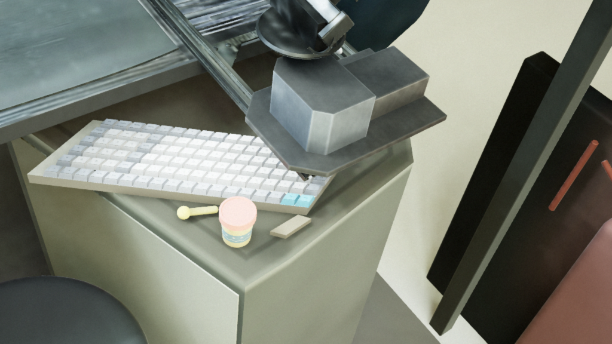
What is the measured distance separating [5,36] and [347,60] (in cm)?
45.4

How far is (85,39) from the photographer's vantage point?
2.861 feet

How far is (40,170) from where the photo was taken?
0.831 metres

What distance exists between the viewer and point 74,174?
2.715 ft

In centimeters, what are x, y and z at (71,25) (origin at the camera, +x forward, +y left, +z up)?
(88.9, 32.1, 20.1)

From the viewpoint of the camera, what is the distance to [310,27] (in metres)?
0.694

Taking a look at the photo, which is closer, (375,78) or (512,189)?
(375,78)

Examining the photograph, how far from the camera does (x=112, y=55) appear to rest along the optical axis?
2.808ft

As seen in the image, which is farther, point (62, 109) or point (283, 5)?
point (62, 109)

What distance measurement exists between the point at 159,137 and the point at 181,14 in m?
0.175

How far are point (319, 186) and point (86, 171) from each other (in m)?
0.299

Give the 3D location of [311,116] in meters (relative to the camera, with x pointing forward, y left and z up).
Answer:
(0.701, -0.005, 0.060)

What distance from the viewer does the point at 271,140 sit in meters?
0.747

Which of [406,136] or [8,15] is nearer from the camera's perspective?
[406,136]

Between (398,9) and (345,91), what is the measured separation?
0.213m

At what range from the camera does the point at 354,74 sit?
2.586 ft

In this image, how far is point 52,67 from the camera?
0.828m
